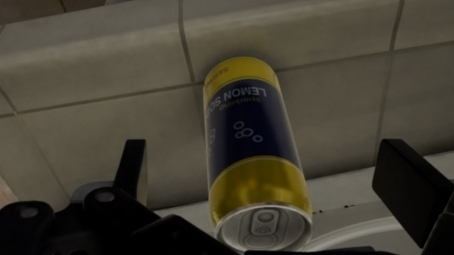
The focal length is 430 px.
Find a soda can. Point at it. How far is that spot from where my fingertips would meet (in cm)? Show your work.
Where the fingertips would meet: pixel (255, 149), depth ≈ 17.2 cm
Soda can: pixel (250, 132), depth ≈ 26.2 cm
Ahead = object depth − fingertip depth = 26.2 − 17.2 = 9.0 cm
Right of the fingertips ≈ 1.1 cm
Down from the fingertips ≈ -0.8 cm
Straight-line distance = √(ahead² + right² + down²) = √(9.0² + 1.1² + (-0.8)²) = 9.1 cm
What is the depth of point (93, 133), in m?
0.388
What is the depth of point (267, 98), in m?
0.291
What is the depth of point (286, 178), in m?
0.238
